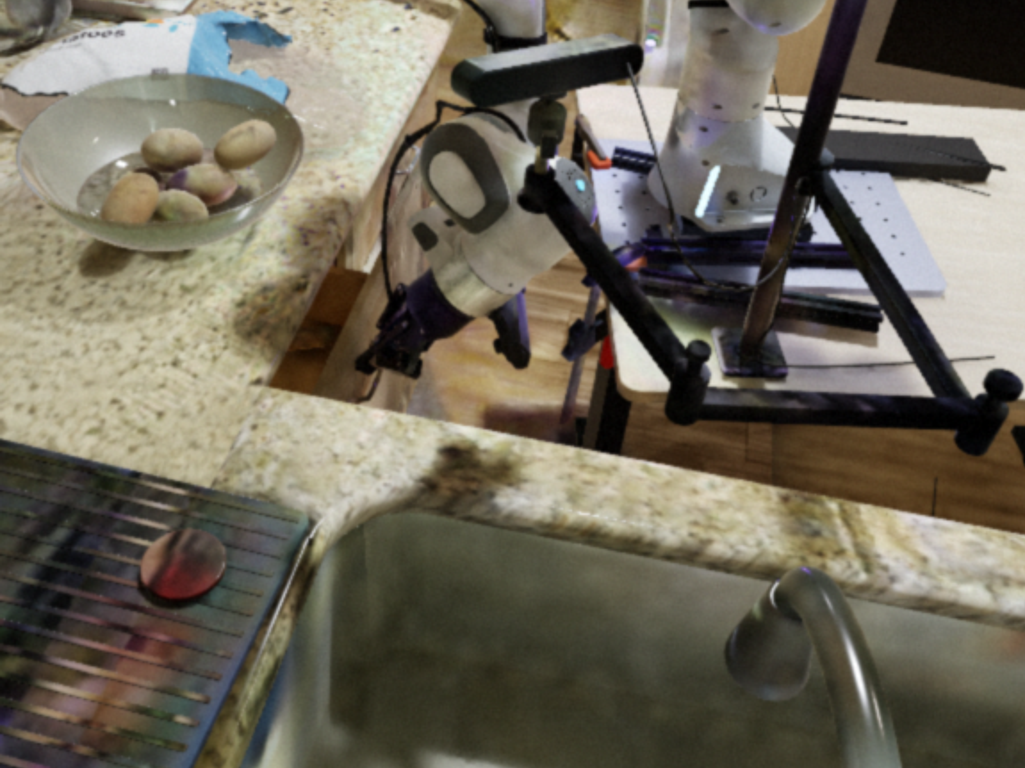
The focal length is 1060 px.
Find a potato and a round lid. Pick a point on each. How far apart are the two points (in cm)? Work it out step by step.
Potato: pixel (173, 141), depth ≈ 119.1 cm
Round lid: pixel (173, 572), depth ≈ 85.8 cm
Difference in the image plane ≈ 41.7 cm
Depth difference = 119.1 - 85.8 = 33.3 cm
Straight-line distance = √(difference in the image plane² + depth difference²) = √(41.7² + 33.3²) = 53.4 cm
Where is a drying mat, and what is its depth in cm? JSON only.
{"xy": [88, 622], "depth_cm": 82.6}
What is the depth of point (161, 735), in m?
0.769
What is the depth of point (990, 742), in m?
1.074
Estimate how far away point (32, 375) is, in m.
1.023
